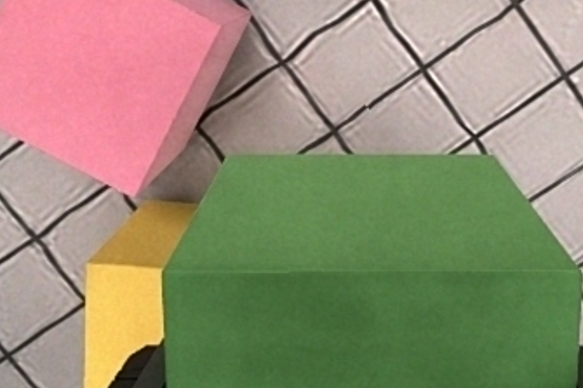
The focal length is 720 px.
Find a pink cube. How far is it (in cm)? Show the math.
Pixel: (127, 75)
Edge pixels: (0, 5), (203, 109)
Apparent size = √((203 − 0)² + (109 − 5)²) = 228 px
Physical size ≈ 8.4 cm
Depth = focal length × physical size ÷ apparent size = 720 × 8.4 ÷ 228 = 26.5 cm
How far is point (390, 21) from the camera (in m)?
0.307
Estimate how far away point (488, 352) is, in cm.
11.9
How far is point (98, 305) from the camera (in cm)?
25.7
